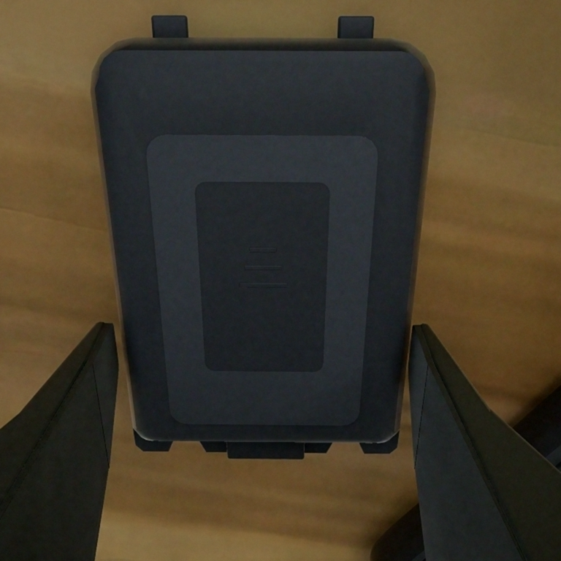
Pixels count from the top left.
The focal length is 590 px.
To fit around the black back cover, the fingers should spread 6 cm.
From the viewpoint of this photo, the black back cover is 11 cm away.
